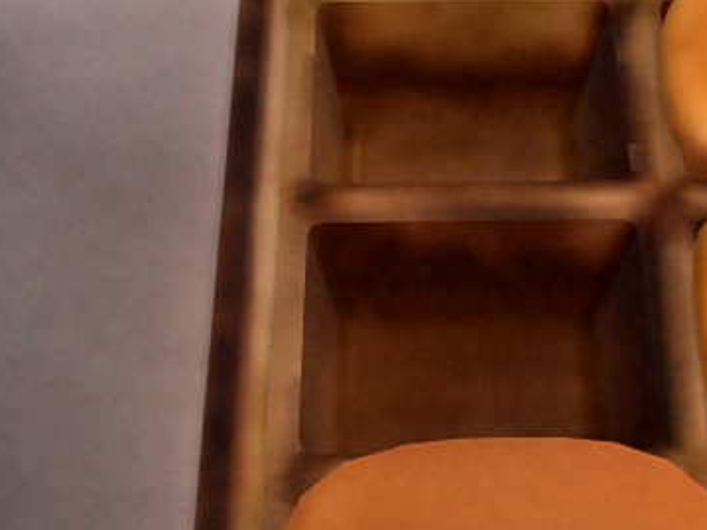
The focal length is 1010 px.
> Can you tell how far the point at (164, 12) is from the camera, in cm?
19.6 centimeters
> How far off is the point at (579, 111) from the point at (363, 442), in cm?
8.4 centimeters
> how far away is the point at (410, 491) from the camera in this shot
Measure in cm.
11.6 centimeters
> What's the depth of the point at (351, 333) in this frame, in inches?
7.9 inches
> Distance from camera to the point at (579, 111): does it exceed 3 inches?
Yes
